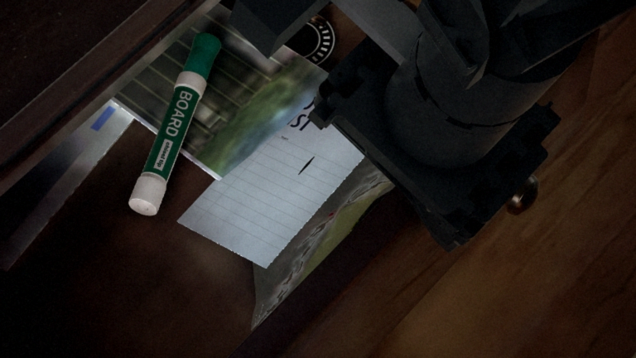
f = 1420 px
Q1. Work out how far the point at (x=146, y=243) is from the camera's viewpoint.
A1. 81 centimeters

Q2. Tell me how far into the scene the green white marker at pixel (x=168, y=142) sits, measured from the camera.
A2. 83 centimeters

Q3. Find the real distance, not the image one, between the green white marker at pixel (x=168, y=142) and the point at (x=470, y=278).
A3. 66 centimeters

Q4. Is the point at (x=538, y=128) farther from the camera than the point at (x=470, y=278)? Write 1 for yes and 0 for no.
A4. 0

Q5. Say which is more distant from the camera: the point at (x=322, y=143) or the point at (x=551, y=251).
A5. The point at (x=551, y=251)

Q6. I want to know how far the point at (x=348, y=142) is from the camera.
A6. 83 centimeters

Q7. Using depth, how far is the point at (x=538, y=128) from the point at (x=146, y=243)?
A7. 25 centimeters

